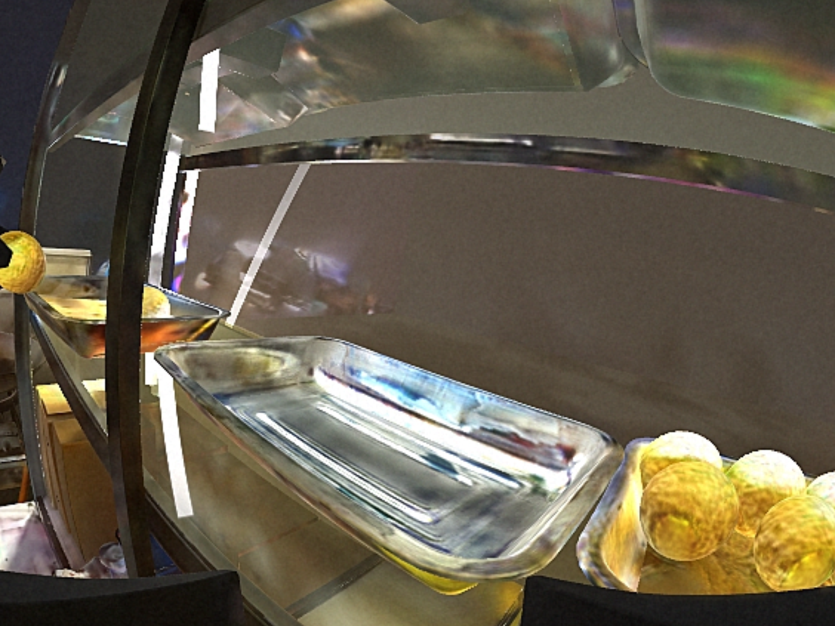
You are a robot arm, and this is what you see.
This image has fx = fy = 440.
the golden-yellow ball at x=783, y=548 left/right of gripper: right
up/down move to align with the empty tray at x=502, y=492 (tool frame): down 3.8cm
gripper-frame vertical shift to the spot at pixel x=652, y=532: down 4.3cm
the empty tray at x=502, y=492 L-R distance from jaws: right 6.5cm
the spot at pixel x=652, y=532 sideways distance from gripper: right 12.8cm
